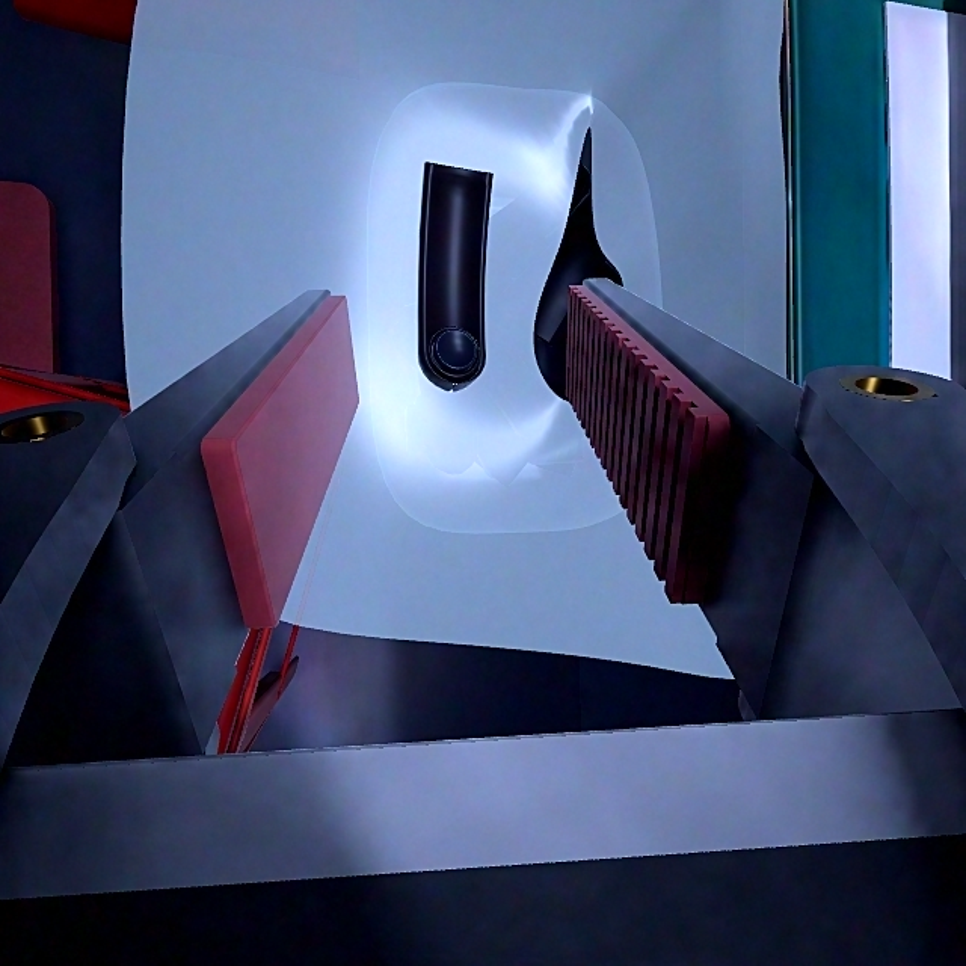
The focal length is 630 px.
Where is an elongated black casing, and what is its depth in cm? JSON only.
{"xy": [462, 293], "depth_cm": 24.1}
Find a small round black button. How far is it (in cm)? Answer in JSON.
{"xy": [446, 353], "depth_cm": 23.1}
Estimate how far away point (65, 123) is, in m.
0.820
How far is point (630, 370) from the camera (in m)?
0.078
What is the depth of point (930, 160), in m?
0.222
